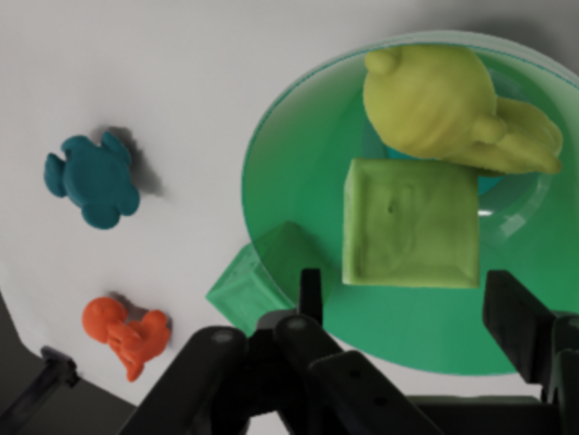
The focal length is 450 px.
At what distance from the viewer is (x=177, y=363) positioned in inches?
4.02

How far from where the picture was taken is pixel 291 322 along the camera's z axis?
0.117 meters

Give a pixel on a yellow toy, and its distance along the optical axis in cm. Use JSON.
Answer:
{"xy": [463, 114], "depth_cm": 14.2}

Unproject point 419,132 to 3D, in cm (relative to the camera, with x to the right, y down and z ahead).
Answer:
(4.3, -2.8, 14.7)

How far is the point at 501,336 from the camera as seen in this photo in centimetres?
14.7

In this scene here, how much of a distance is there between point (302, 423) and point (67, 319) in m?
0.496

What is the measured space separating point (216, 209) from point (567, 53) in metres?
0.229

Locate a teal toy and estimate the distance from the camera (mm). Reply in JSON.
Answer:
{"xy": [112, 195], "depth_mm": 306}

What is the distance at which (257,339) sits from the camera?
0.121m

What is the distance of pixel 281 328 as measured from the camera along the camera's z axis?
0.379 feet

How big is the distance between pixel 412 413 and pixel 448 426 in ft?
0.038

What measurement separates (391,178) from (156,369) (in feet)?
1.390

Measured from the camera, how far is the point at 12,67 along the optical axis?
1.070 feet

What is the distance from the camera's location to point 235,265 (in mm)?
317

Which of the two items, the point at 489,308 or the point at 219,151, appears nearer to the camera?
the point at 489,308

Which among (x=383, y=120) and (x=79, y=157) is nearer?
(x=383, y=120)

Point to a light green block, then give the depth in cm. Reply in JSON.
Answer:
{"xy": [410, 240], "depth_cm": 18.7}

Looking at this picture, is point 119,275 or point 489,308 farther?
point 119,275

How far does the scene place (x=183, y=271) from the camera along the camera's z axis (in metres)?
0.388

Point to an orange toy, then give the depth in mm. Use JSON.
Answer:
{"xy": [95, 316], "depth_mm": 432}

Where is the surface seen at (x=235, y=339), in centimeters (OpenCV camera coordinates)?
(-1.3, 2.9, 11.1)
